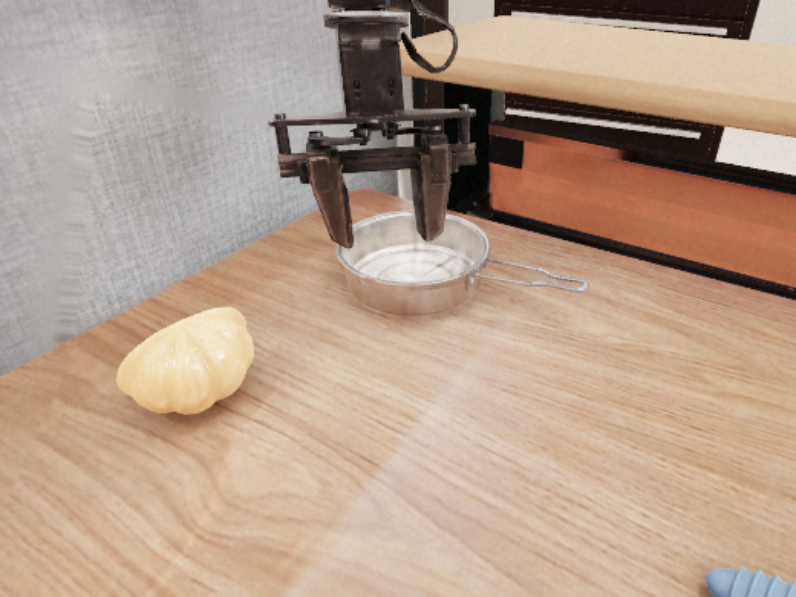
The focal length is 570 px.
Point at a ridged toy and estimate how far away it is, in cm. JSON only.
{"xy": [201, 340], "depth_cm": 26.0}
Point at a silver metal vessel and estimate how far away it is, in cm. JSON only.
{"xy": [409, 279], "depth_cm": 38.7}
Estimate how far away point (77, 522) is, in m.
0.23
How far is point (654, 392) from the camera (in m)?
0.30
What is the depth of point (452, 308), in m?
0.35
